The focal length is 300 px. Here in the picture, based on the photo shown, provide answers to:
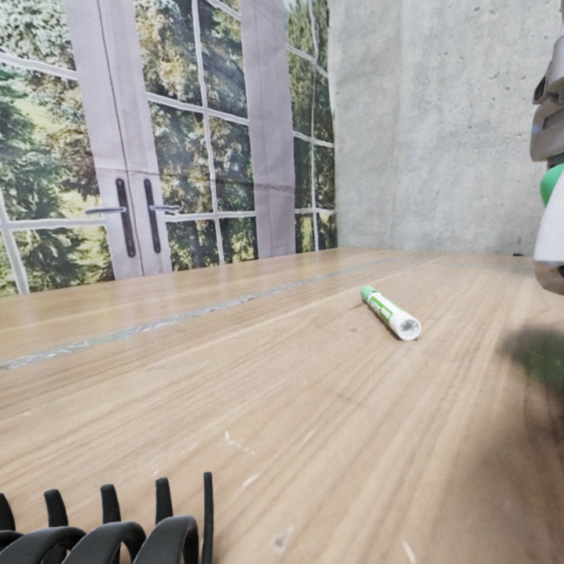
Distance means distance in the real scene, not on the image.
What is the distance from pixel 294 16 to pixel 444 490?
0.984m

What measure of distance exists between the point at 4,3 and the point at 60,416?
50.7 cm

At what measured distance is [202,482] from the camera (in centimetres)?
10.6

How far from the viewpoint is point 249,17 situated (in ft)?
2.116

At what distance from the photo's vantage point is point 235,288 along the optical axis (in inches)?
16.25

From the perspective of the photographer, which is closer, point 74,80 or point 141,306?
point 141,306

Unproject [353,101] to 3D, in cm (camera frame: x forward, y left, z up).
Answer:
(90.1, -21.6, 54.6)

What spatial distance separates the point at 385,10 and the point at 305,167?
1.495ft

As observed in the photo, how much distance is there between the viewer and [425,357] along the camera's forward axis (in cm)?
19.7

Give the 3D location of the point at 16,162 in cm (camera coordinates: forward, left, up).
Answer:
(39.0, 34.2, 15.4)

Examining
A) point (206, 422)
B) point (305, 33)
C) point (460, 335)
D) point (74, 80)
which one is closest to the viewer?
point (206, 422)

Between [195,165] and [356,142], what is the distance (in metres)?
0.557

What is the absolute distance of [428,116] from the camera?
30.43 inches

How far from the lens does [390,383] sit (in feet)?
0.544

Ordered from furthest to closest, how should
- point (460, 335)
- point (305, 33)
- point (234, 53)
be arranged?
point (305, 33), point (234, 53), point (460, 335)

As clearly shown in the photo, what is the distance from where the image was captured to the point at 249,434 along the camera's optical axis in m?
0.129

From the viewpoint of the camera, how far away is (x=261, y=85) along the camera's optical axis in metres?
0.689

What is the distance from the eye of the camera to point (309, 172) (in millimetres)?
882

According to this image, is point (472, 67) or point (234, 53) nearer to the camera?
point (234, 53)

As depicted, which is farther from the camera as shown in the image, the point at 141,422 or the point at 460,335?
the point at 460,335

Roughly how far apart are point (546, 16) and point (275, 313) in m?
0.848

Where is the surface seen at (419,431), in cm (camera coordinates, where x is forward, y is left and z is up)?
(12.8, -6.0, -6.5)

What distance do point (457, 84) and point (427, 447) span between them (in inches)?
35.15
